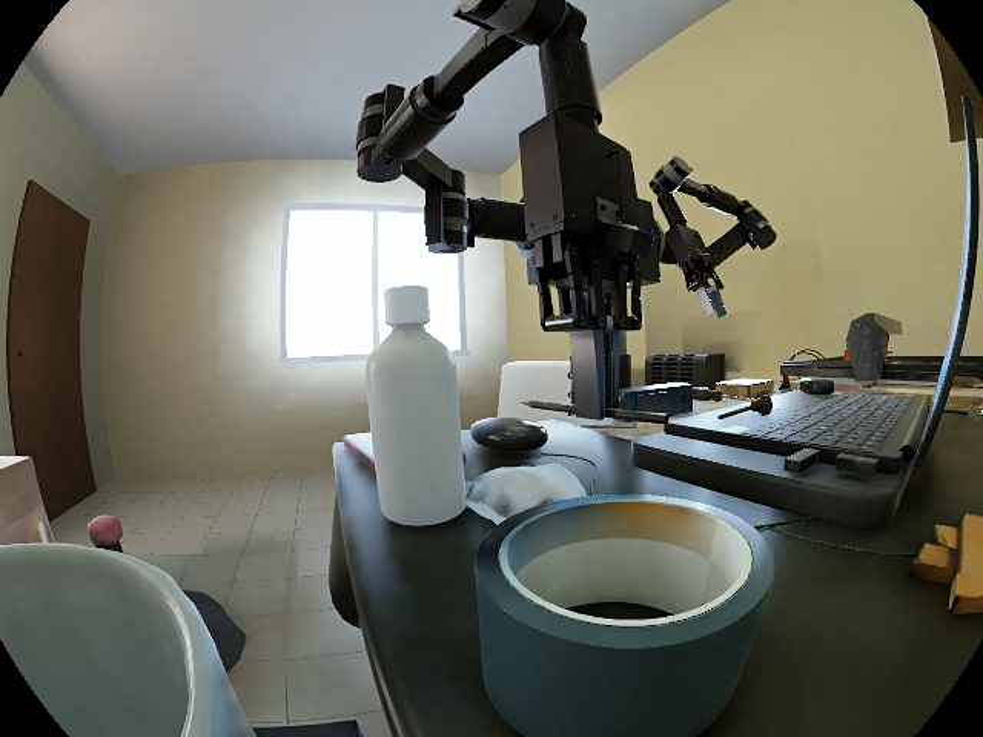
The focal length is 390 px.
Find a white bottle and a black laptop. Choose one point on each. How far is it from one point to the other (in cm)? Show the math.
White bottle: pixel (427, 364), depth: about 21.8 cm
Black laptop: pixel (865, 430), depth: about 20.4 cm
Offset across the image: about 34.1 cm
Depth offset = 21.8 - 20.4 = 1.4 cm
Straight-line distance = sqrt(offset across the image^2 + depth offset^2) = sqrt(34.1^2 + 1.4^2) = 34.1 cm
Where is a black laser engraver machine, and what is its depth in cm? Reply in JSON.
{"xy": [868, 344], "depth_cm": 50.9}
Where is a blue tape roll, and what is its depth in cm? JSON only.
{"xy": [584, 677], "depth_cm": 6.1}
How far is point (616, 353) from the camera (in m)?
0.274
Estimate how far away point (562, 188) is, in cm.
23.0
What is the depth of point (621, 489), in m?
0.271
